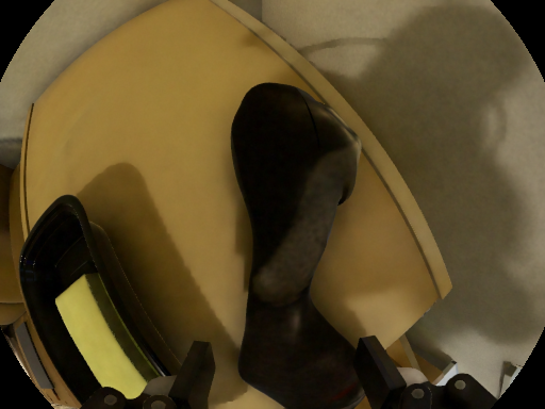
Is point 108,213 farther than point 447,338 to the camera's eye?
No

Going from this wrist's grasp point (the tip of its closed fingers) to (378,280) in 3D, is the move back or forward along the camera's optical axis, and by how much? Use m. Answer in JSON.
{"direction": "forward", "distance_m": 0.042}

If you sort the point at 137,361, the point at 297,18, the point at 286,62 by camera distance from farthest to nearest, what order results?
the point at 297,18 → the point at 286,62 → the point at 137,361

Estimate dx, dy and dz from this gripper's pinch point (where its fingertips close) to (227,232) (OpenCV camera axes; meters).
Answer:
(-0.037, -0.057, 0.045)

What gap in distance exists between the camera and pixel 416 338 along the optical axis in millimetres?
385

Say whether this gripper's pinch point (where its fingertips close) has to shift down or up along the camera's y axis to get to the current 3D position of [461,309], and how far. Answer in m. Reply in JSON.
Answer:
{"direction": "down", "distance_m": 0.097}

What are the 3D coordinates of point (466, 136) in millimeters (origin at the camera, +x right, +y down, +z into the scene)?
(189, -66, 129)

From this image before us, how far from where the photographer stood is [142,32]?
0.567ft

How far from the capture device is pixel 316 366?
0.092 metres

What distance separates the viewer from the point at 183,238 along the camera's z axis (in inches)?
5.25

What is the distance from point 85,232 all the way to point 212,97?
5.52 inches

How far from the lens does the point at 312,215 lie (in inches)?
3.94

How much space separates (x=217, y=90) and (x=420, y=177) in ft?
0.847

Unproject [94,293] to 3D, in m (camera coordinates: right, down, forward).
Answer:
(-0.131, 0.065, 0.101)

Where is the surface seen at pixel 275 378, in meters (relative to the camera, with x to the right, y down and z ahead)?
(0.002, 0.103, 0.091)

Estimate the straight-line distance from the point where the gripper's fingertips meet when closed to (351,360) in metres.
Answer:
0.052

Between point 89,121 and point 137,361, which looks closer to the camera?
point 137,361

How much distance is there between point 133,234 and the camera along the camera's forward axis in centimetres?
13.2

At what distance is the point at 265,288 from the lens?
10.0cm

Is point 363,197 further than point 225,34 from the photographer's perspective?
No

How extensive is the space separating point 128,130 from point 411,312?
0.292 m

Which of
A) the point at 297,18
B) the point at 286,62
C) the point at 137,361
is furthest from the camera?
the point at 297,18

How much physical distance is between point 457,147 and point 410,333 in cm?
54.9

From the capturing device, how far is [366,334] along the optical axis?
4.89 inches

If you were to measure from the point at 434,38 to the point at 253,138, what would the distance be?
0.636 feet

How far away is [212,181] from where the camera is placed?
14.0 centimetres

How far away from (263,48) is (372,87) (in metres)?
0.150
